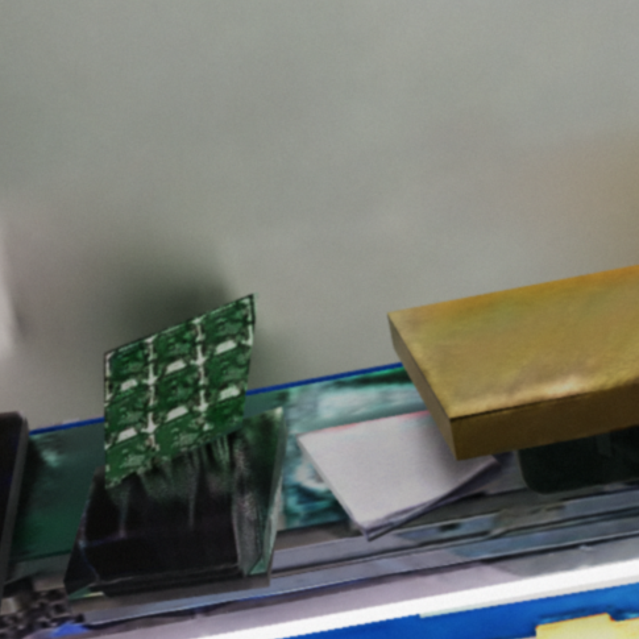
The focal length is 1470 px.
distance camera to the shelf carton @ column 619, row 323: 4.0 feet.
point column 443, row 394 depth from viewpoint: 3.8 feet.
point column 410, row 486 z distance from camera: 4.1 feet.
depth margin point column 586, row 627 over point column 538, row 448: 1.5 feet.
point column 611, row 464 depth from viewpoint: 4.0 feet.
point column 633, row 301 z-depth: 4.1 feet.
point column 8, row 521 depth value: 4.4 feet.
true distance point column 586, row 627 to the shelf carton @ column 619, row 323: 1.9 feet.
